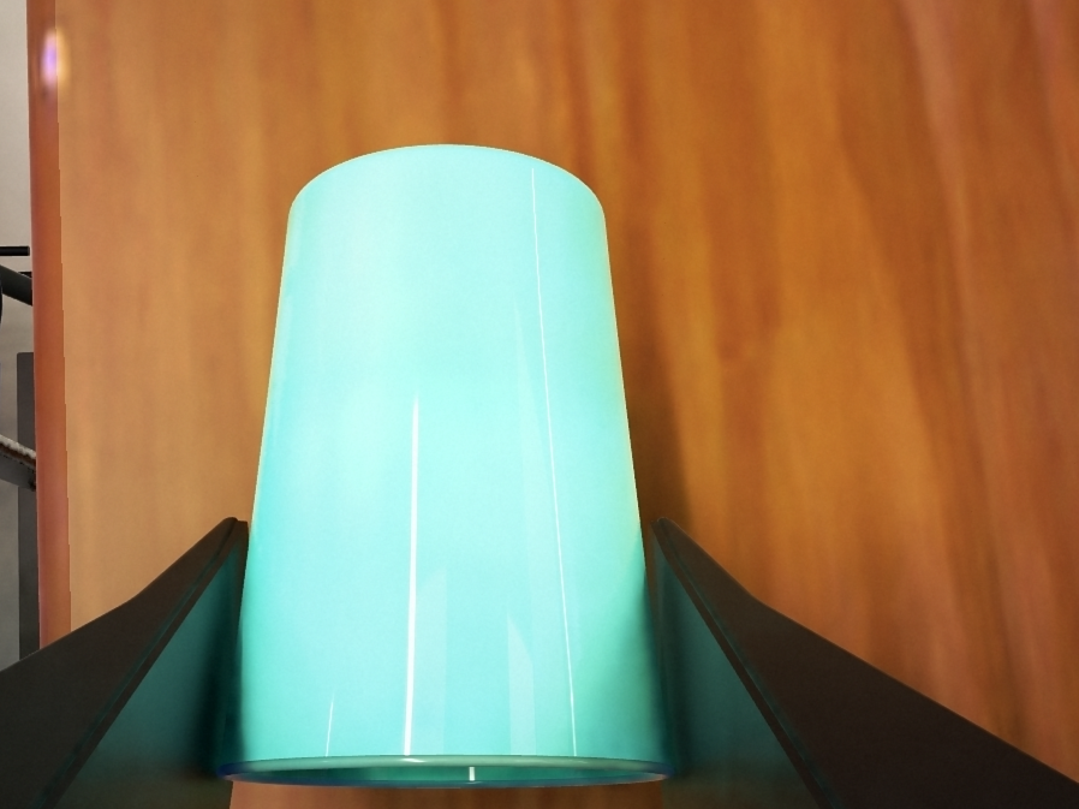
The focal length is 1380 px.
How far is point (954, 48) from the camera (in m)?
0.239
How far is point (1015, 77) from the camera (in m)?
0.239
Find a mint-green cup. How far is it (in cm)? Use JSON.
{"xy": [393, 411], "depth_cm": 14.0}
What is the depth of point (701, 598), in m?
0.138
